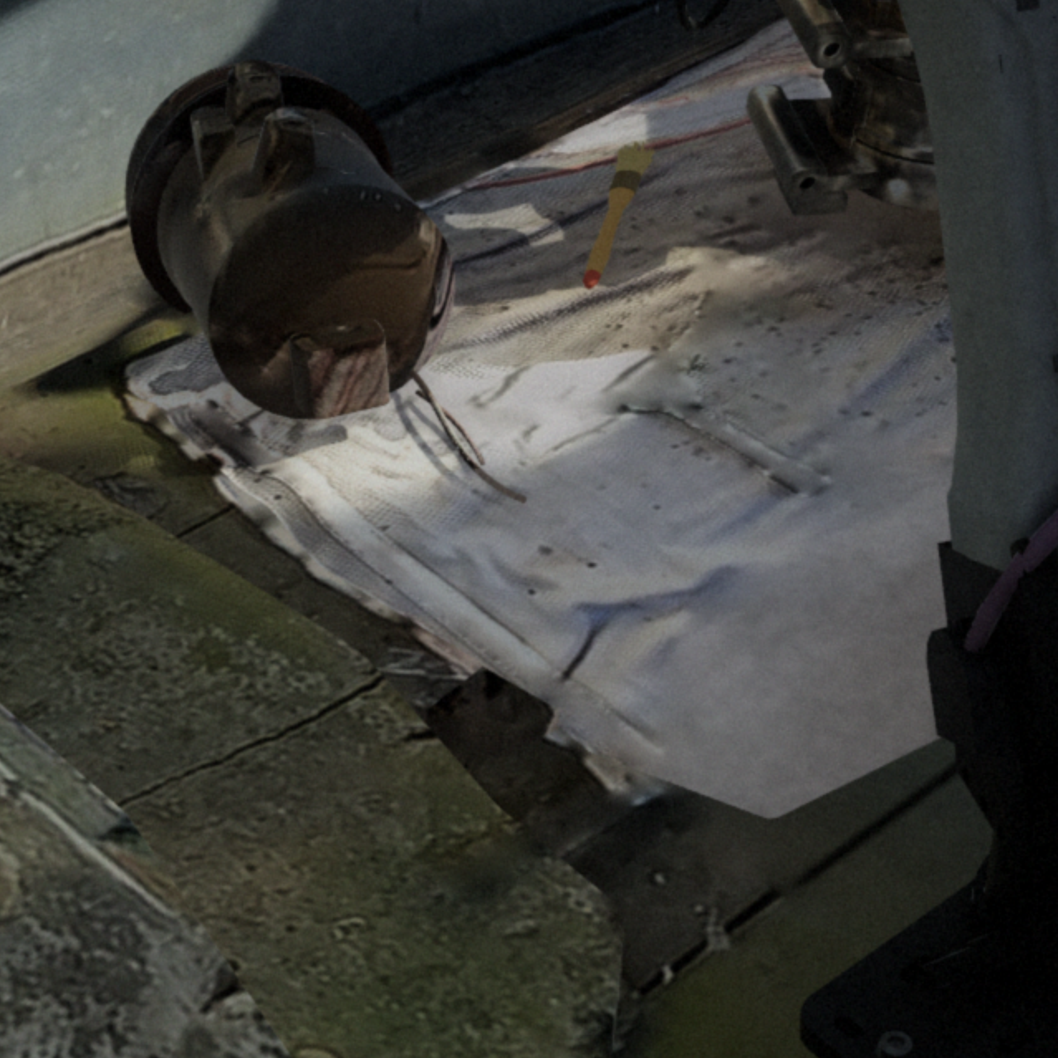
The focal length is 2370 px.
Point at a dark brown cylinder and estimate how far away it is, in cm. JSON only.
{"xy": [290, 191], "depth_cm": 100.6}
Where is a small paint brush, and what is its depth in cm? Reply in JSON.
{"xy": [625, 173], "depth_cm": 118.4}
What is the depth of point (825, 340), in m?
1.07
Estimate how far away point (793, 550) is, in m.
0.96
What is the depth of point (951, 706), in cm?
73.4
